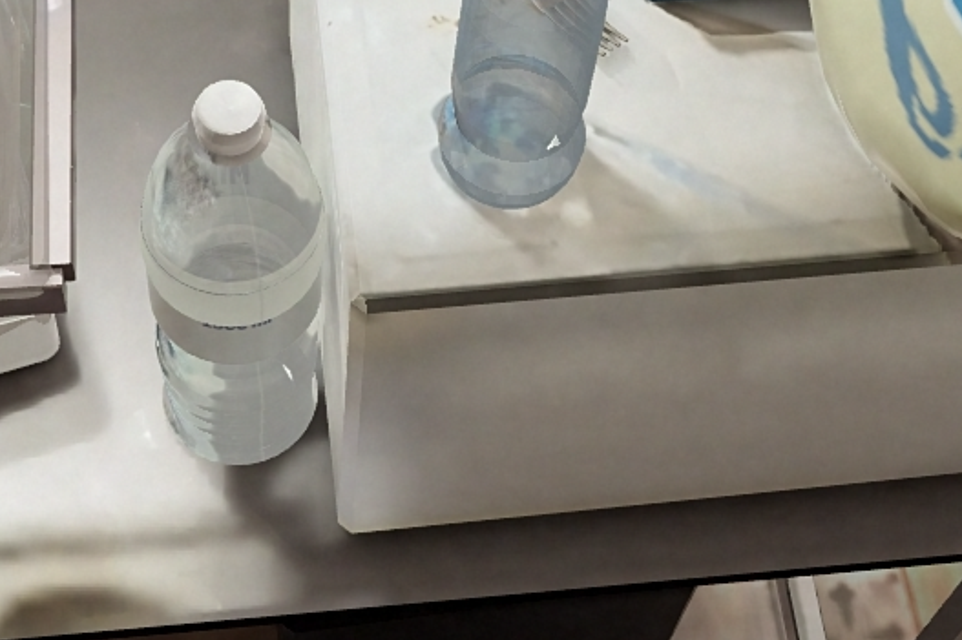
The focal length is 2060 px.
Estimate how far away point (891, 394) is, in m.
1.11
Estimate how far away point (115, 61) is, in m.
1.35
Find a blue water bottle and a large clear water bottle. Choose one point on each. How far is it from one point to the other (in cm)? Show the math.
Blue water bottle: at (519, 115), depth ≈ 90.3 cm
Large clear water bottle: at (192, 234), depth ≈ 99.5 cm
Gap in the image plane ≈ 16.9 cm
Depth gap = 99.5 − 90.3 = 9.2 cm
Total distance = √(gap in the image plane² + depth gap²) = √(16.9² + 9.2²) = 19.2 cm
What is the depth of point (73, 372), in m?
1.23
